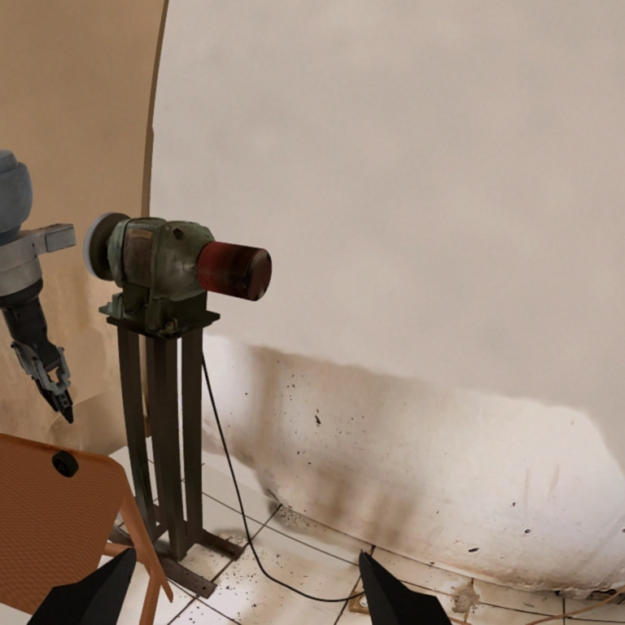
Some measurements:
How much does the wrist need to advance for the fingertips to be even with the dark red cylinder @ (246, 274)? Roughly is fine.
Estimated 40 cm.
Would a 10 cm advance of the TCP along its approach vector fall short of point (43, 569)? True or false?
True.
I need the distance from the fingertips to point (15, 573). Roughly is fine.
It measures 38 cm.
Give the horizontal offset in the image from the fingertips to point (43, 569). Roughly is fine.
It's 24 cm left.
